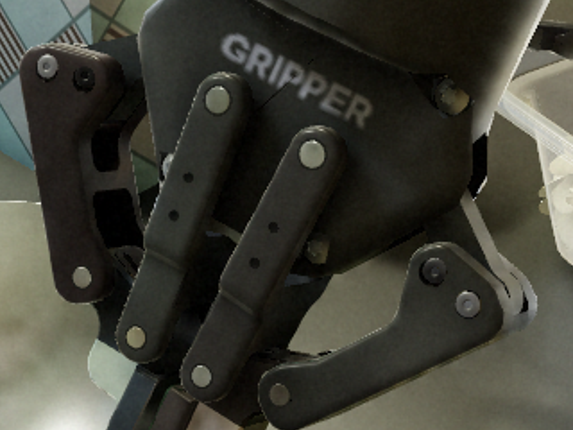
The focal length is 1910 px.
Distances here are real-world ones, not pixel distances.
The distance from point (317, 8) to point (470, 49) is 3.3 cm.
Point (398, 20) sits 38.0 cm from the camera.
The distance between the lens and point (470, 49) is 38.8 cm.
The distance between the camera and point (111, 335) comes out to 43.4 cm.
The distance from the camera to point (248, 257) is 40.9 cm.
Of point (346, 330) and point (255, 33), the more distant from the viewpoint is point (346, 330).
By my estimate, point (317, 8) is 38.0 cm from the camera.
